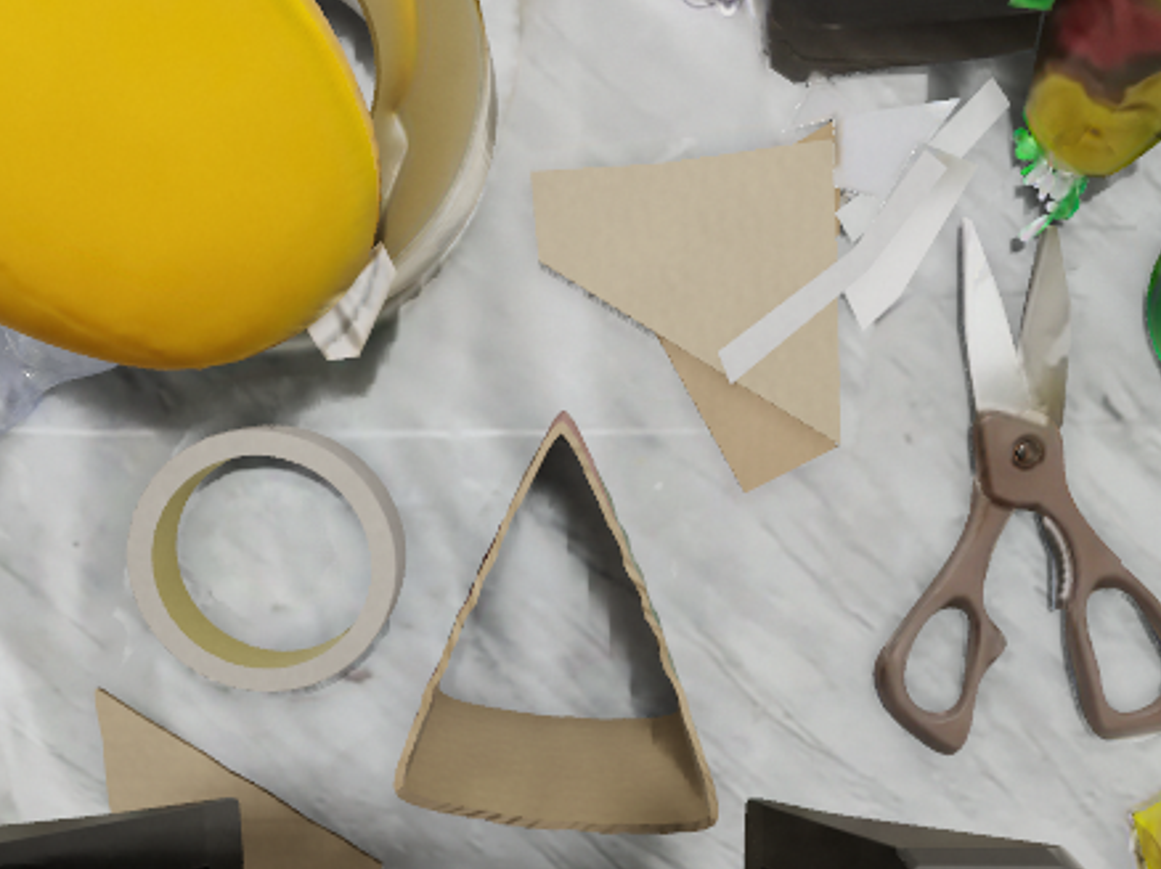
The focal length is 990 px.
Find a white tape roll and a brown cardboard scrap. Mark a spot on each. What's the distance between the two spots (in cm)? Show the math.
White tape roll: at (178, 637), depth ≈ 35.2 cm
Brown cardboard scrap: at (701, 229), depth ≈ 34.7 cm
Gap across the image ≈ 23.4 cm
Depth gap = 35.2 − 34.7 = 0.5 cm
Total distance = √(gap across the image² + depth gap²) = √(23.4² + 0.5²) = 23.4 cm
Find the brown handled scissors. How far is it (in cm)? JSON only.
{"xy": [1021, 480], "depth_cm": 36.0}
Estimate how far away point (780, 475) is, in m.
0.365
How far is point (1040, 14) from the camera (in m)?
0.327
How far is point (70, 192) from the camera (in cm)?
23.7
